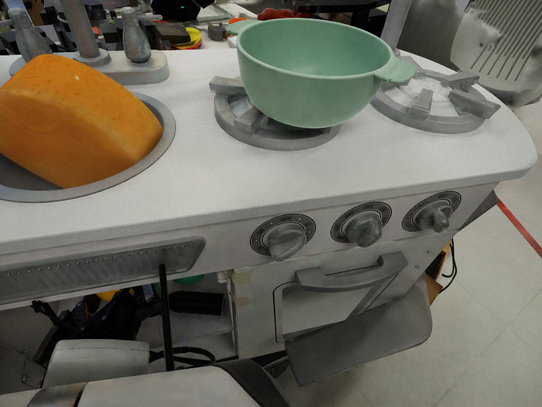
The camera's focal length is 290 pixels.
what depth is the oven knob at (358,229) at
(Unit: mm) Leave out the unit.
260
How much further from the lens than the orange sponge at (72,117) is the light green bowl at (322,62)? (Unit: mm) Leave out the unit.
78
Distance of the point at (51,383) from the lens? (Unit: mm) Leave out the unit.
193
